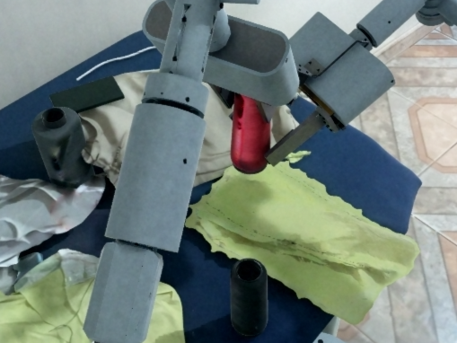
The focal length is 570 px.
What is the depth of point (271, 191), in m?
0.932
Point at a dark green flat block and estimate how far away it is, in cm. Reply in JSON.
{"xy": [79, 101], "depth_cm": 95.1}
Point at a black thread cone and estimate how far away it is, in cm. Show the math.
Pixel: (256, 294)
Opposite edges: (230, 298), (267, 298)
Apparent size = 267 - 230 = 37 px
True size ≈ 4.8 cm
Distance from the camera = focal length × true size / apparent size = 570 × 4.8 / 37 = 73.9 cm
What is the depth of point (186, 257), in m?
0.879
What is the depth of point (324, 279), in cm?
83.5
